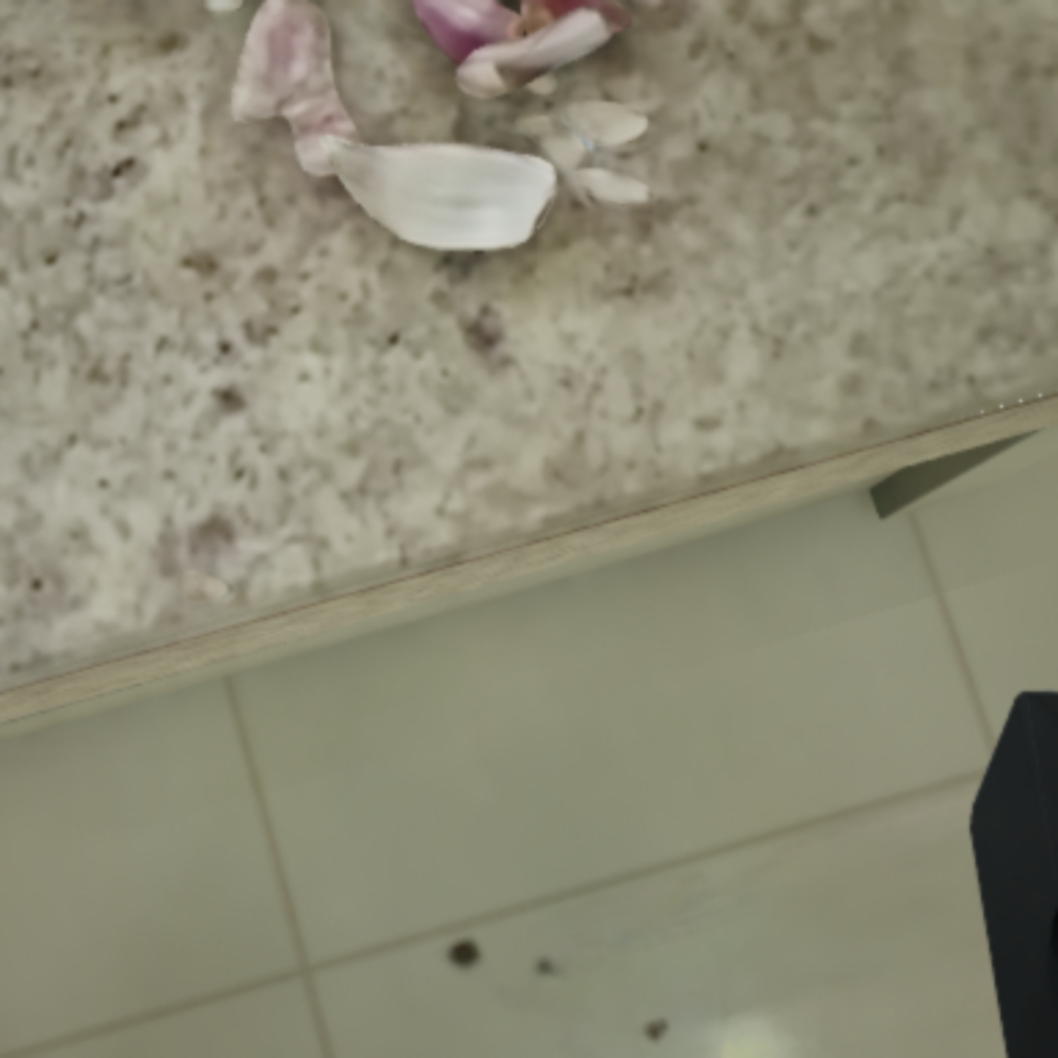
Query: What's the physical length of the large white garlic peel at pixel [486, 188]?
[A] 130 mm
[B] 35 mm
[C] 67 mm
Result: [B]
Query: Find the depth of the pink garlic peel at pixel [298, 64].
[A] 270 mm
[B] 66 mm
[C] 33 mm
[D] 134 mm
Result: [A]
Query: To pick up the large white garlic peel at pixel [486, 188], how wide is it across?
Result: 19 mm
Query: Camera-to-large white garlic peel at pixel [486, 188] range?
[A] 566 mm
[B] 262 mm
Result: [B]
